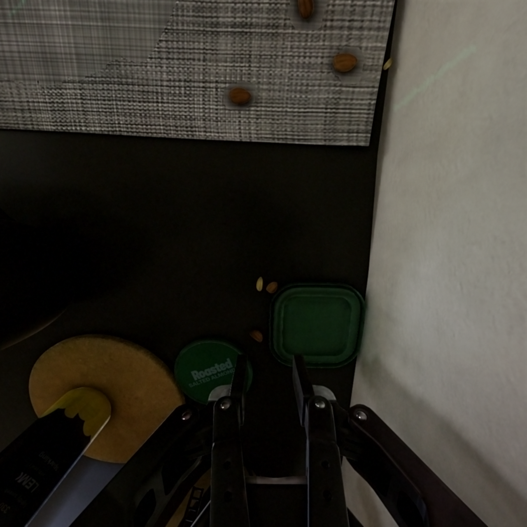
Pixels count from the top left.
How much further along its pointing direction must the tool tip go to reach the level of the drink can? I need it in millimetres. 7 mm
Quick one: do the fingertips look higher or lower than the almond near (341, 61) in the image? Lower
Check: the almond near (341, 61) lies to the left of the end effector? Nope
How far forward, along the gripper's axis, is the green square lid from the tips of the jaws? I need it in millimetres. 64 mm
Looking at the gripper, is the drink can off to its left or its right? Left
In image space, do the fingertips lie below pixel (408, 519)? Nope
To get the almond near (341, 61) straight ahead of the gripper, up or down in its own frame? Up
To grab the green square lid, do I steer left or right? Right
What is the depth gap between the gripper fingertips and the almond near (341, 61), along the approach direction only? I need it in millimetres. 52 mm
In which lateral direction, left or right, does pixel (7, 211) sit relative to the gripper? Left
